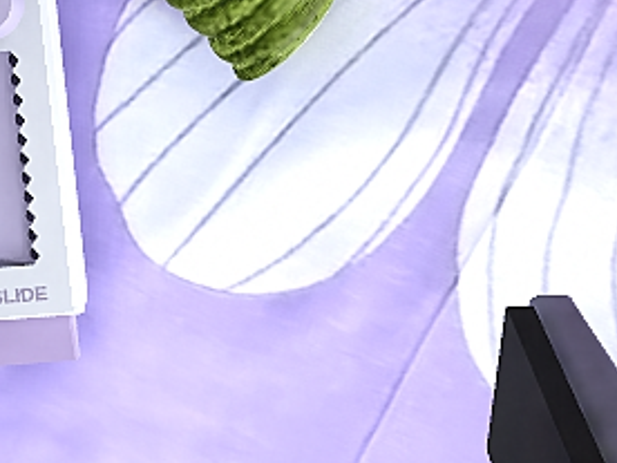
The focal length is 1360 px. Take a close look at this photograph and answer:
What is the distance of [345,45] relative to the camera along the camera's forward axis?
0.798 ft

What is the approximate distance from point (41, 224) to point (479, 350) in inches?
3.37

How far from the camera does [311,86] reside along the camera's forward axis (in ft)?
0.80

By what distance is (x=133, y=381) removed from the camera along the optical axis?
25.3cm

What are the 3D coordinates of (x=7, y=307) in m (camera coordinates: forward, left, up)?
(0.234, 0.052, -0.013)

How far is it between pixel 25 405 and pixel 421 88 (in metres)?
0.09

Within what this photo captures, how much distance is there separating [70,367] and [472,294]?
76mm

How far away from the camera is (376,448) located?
261 millimetres

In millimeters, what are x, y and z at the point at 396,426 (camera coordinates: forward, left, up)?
(260, -17, -37)

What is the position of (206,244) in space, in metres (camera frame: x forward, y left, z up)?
(0.249, 0.019, -0.002)

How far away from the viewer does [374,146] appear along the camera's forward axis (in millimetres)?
248

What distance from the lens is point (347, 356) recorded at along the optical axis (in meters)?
0.26

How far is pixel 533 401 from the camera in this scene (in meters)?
0.14

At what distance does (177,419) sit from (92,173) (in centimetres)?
5.0

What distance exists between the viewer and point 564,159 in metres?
0.25

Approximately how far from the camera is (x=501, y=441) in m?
0.15
